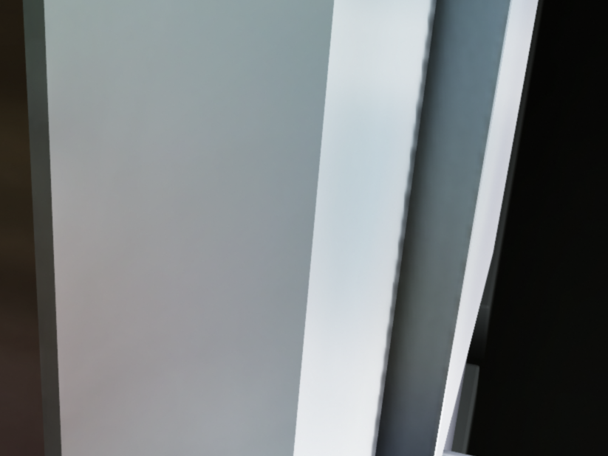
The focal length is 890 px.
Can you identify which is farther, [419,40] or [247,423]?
[419,40]

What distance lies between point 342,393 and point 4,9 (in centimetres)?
10.3

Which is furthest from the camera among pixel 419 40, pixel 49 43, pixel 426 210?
pixel 426 210

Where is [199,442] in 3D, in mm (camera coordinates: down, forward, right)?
(24, 100, -12)

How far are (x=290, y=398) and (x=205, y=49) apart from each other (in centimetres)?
4.4

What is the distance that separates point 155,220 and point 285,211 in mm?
15

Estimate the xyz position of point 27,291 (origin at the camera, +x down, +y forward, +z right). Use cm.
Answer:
(1.3, 17.7, -5.5)

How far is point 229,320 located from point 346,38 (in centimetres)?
3.3

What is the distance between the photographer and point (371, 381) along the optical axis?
0.17 metres

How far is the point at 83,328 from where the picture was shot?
86mm

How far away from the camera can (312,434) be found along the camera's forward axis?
11.9cm

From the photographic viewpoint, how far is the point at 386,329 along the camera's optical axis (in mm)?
176

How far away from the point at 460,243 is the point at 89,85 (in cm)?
11.0

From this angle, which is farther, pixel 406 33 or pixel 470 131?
pixel 470 131

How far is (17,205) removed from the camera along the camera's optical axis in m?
0.18

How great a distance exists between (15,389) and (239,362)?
0.291 feet

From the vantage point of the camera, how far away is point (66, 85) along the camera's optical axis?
0.250 feet

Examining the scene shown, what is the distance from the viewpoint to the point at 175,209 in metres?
0.09

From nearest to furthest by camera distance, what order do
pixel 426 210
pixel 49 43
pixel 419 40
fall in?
pixel 49 43 < pixel 419 40 < pixel 426 210

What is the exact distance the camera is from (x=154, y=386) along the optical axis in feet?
0.31

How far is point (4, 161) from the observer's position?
177mm

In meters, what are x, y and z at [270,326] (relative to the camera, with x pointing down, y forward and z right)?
(0.011, 0.099, -0.004)

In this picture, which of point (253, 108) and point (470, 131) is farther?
point (470, 131)
